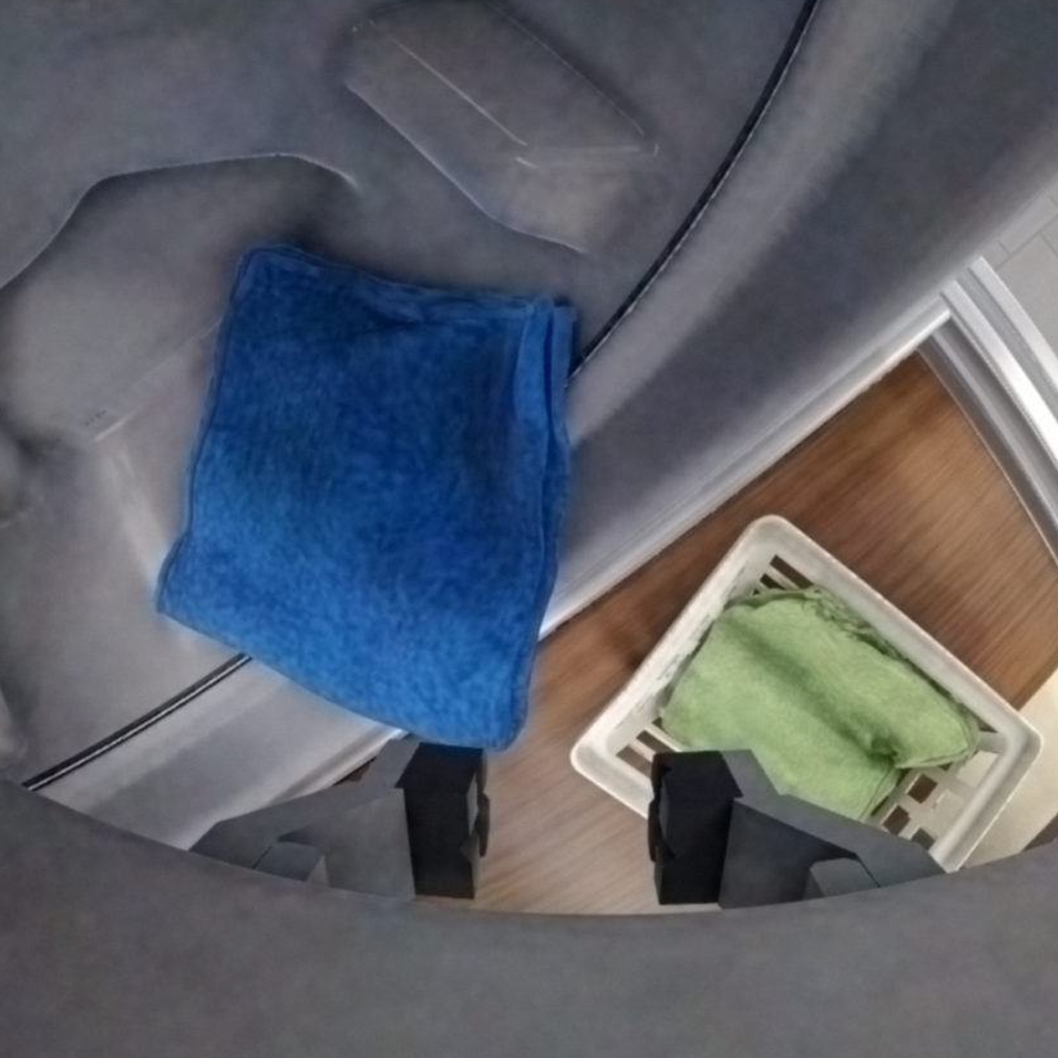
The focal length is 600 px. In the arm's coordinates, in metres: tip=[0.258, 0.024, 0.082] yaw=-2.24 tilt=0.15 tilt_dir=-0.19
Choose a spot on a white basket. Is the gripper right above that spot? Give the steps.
White basket: pixel (643, 710)
Going straight down, the gripper lands at: (602, 646)
Offset right in the picture ≈ 0.016 m
Offset up in the picture ≈ -0.022 m
Picture right, in the arm's axes = (cos(yaw), sin(yaw)) = (cos(-2.24), sin(-2.24)) = (-0.620, -0.784)
Picture up, in the arm's axes = (-sin(yaw), cos(yaw)) = (0.784, -0.620)
Move = offset right × picture right + offset up × picture up = 0.016 × (-0.620, -0.784) + (-0.022) × (0.784, -0.620) = (-0.027, 0.001) m
Goal = tip + move = (0.258, 0.024) + (-0.027, 0.001) = (0.231, 0.025) m
Distance to move = √((-0.027)² + 0.001²) = 0.027 m
Lined up (within 0.02 m)? 0.027 ≥ 0.02, so no
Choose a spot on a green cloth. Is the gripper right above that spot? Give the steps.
Green cloth: pixel (770, 669)
Going straight down, the gripper lands at: (602, 646)
Offset right in the picture ≈ 0.066 m
Offset up in the picture ≈ -0.006 m
Picture right, in the arm's axes = (cos(yaw), sin(yaw)) = (cos(-2.24), sin(-2.24)) = (-0.620, -0.784)
Picture up, in the arm's axes = (-sin(yaw), cos(yaw)) = (0.784, -0.620)
Move = offset right × picture right + offset up × picture up = 0.066 × (-0.620, -0.784) + (-0.006) × (0.784, -0.620) = (-0.046, -0.048) m
Goal = tip + move = (0.258, 0.024) + (-0.046, -0.048) = (0.212, -0.024) m
Distance to move = √((-0.046)² + (-0.048)²) = 0.066 m
Lined up (within 0.02 m)? 0.066 ≥ 0.02, so no
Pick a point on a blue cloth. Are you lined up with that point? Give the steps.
Blue cloth: pixel (440, 563)
Going straight down, the gripper lands at: (602, 646)
Offset right in the picture ≈ -0.032 m
Offset up in the picture ≈ 0.034 m
Picture right, in the arm's axes = (cos(yaw), sin(yaw)) = (cos(-2.24), sin(-2.24)) = (-0.620, -0.784)
Picture up, in the arm's axes = (-sin(yaw), cos(yaw)) = (0.784, -0.620)
Move = offset right × picture right + offset up × picture up = -0.032 × (-0.620, -0.784) + 0.034 × (0.784, -0.620) = (0.046, 0.004) m
Goal = tip + move = (0.258, 0.024) + (0.046, 0.004) = (0.304, 0.028) m
Distance to move = √(0.046² + 0.004²) = 0.046 m
Lined up (within 0.02 m)? 0.046 ≥ 0.02, so no
